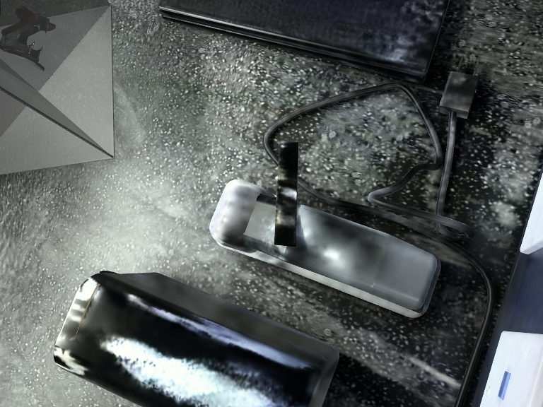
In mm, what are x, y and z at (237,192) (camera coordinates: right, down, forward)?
(-24, -8, 407)

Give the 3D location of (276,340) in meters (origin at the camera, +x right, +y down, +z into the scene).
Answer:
(0.003, 0.089, 0.375)

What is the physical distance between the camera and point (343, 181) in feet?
1.50

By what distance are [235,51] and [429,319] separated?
10.75 inches

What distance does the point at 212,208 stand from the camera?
0.48 metres

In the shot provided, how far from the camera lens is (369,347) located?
1.405 feet

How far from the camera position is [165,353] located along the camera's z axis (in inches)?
14.06

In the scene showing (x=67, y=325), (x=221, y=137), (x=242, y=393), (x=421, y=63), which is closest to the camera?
(x=242, y=393)

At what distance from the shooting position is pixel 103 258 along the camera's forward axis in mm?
490

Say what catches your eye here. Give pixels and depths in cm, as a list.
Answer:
- black power cable (457, 82): 43.5 cm
- black electric pencil sharpener (246, 364): 34.6 cm

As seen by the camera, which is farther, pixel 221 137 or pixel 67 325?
pixel 221 137

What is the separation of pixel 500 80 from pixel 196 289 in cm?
28.5

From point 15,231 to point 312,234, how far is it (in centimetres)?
28.7

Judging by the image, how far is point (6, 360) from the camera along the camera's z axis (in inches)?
19.35

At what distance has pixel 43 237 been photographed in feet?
1.66

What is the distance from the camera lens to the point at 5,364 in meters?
0.49

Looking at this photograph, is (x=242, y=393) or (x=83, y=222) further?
(x=83, y=222)

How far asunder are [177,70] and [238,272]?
0.618 ft
